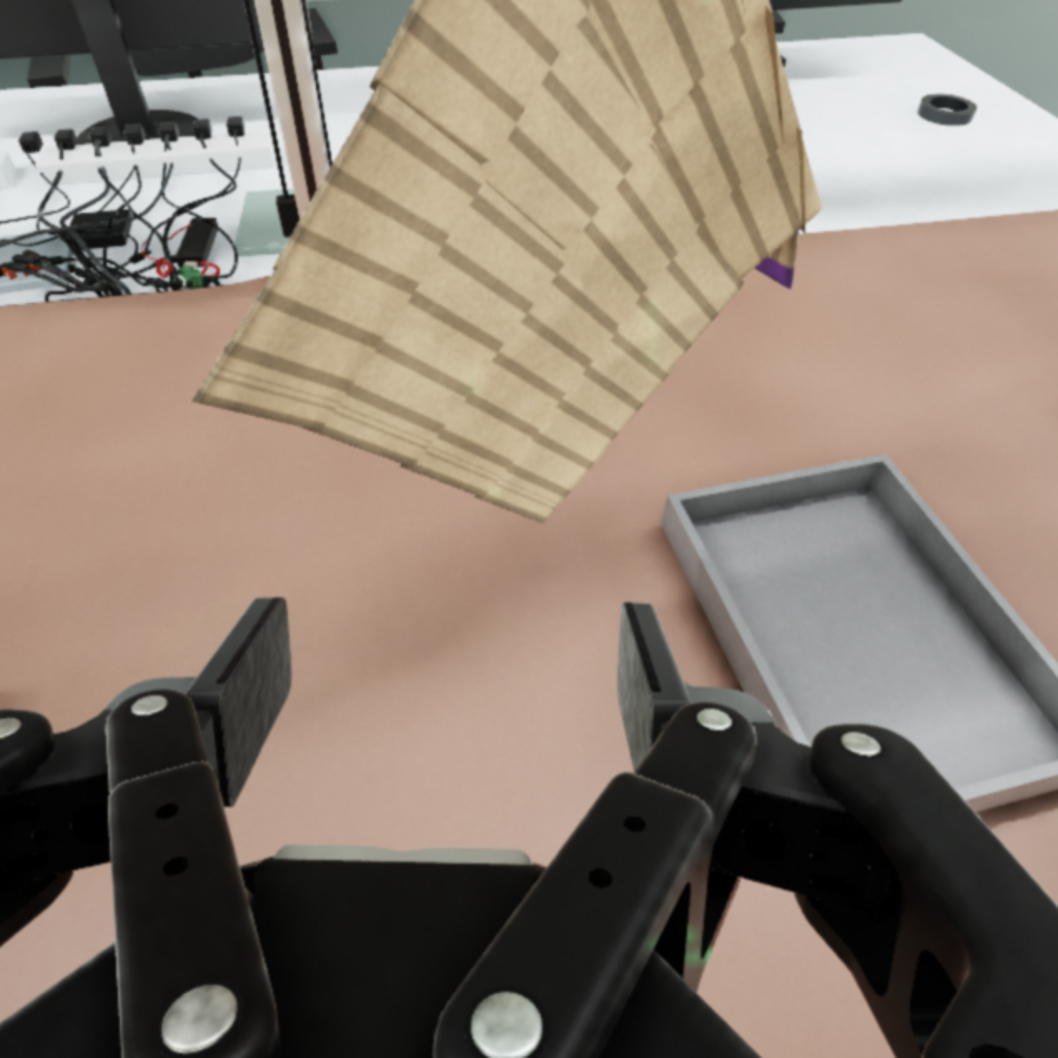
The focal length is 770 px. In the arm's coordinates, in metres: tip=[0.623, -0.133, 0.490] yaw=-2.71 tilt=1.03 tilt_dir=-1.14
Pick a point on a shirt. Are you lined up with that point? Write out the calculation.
Shirt: at (519, 177)
Going straight down, the gripper lands at: (486, 989)
Gap right in the picture ~ 0.013 m
Gap up in the picture ~ 0.250 m
Picture right, in the arm's axes = (cos(yaw), sin(yaw)) = (cos(-2.71), sin(-2.71)) = (-0.908, -0.418)
Picture up, in the arm's axes = (-sin(yaw), cos(yaw)) = (0.418, -0.908)
Move = gap right * picture right + gap up * picture up = 0.013 * (-0.908, -0.418) + 0.250 * (0.418, -0.908) = (0.093, -0.232) m
Goal = tip + move = (0.623, -0.133) + (0.093, -0.232) = (0.716, -0.365) m
Length of the move = sqrt(0.093**2 + (-0.232)**2) = 0.250 m
Lined up (within 0.02 m)? 0.250 >= 0.02, so no
